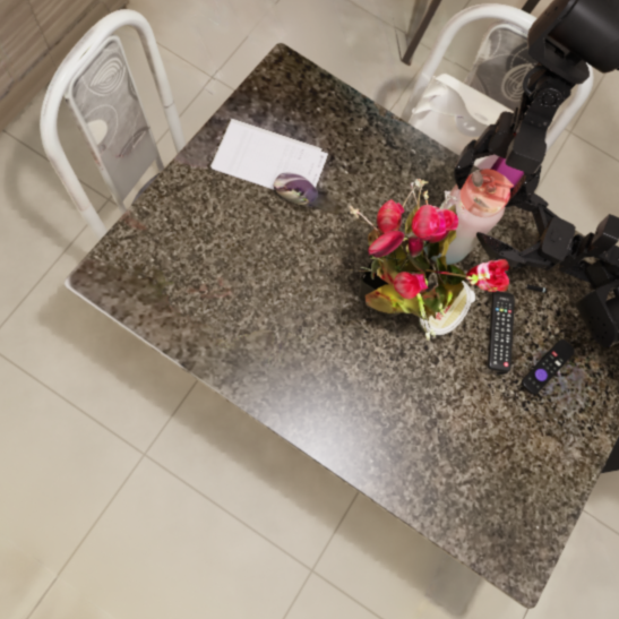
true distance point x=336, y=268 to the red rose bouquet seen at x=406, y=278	0.32 m
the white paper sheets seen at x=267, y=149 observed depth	1.38 m
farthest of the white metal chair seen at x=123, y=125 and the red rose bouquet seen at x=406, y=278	the white metal chair
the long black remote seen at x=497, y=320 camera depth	1.31 m
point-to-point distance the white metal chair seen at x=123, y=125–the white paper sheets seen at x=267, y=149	0.31 m
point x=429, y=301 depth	1.11 m
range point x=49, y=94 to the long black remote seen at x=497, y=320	0.94 m
